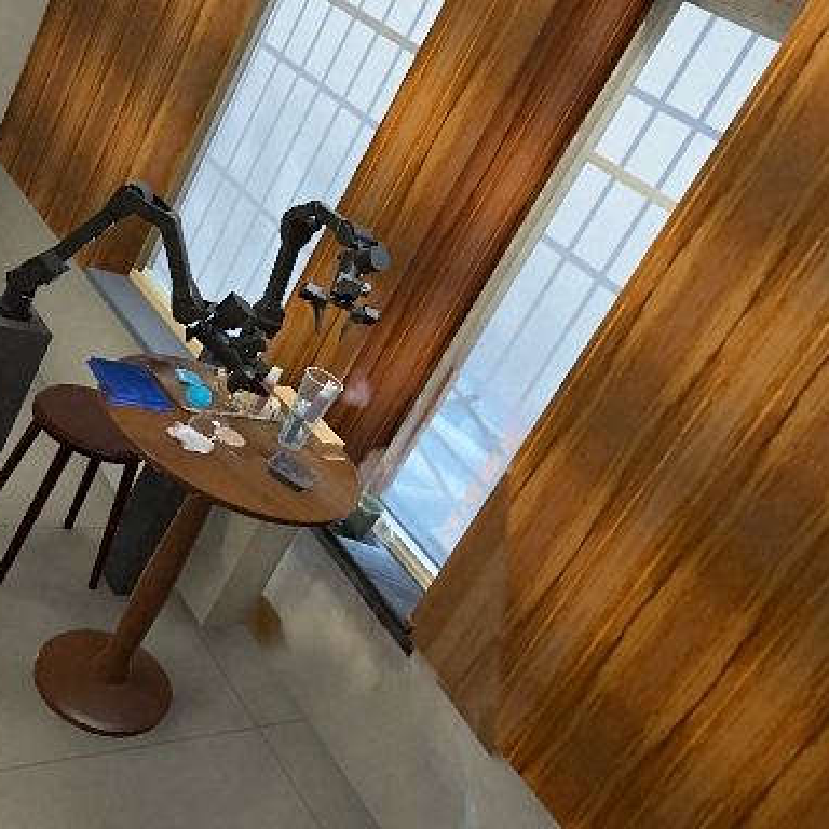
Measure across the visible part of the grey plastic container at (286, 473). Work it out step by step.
Physical span ~ 11.0 cm
Edge pixels: (270, 457), (311, 485)
Apparent span = sqrt((311 - 270)**2 + (485 - 457)**2) = 50 px
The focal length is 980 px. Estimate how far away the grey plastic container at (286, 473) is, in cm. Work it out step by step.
Depth = focal length * physical span / apparent span = 980 * 11.0 / 50 = 215.6 cm
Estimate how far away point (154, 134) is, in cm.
323.9
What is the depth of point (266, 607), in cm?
283.0
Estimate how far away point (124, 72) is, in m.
3.376
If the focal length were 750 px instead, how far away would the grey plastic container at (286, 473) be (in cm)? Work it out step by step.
Depth = focal length * physical span / apparent span = 750 * 11.0 / 50 = 165.0 cm
